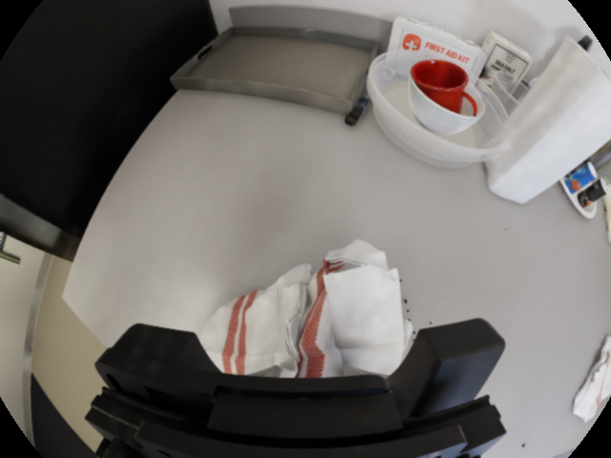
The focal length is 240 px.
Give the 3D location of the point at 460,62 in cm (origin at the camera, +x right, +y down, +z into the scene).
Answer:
(30.9, -33.2, 32.6)

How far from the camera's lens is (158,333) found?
1.73 inches

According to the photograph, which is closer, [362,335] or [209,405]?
[209,405]

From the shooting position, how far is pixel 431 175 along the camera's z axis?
1.103 feet

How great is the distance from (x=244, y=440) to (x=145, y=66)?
640 mm

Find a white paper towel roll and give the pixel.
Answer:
(551, 150)

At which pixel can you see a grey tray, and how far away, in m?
(334, 75), 0.415 m

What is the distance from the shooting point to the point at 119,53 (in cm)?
29.2

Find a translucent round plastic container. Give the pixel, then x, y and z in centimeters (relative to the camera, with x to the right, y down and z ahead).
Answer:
[435, 156], at (19.0, -10.6, 30.3)

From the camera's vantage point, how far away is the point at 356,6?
0.366 meters

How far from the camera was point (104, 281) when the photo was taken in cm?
29.5

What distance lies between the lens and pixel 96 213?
339mm

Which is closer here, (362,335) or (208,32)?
(362,335)

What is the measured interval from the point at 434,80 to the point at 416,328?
1.272 ft

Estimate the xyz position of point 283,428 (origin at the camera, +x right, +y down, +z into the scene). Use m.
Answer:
(-0.003, 0.029, 0.026)

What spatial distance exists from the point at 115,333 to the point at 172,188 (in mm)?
254

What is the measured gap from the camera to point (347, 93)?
15.51 inches

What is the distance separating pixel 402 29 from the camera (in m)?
0.323

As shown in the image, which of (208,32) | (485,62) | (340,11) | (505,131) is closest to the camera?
(505,131)

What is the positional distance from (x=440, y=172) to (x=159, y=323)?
481mm
